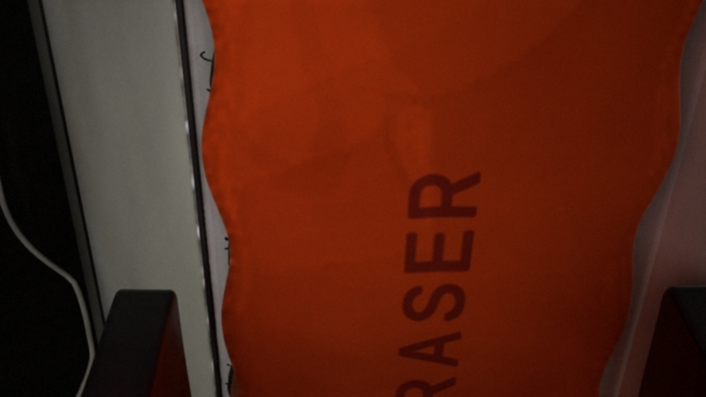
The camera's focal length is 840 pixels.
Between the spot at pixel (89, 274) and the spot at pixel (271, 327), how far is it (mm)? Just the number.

1081

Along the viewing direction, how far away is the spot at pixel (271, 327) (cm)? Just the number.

10.7

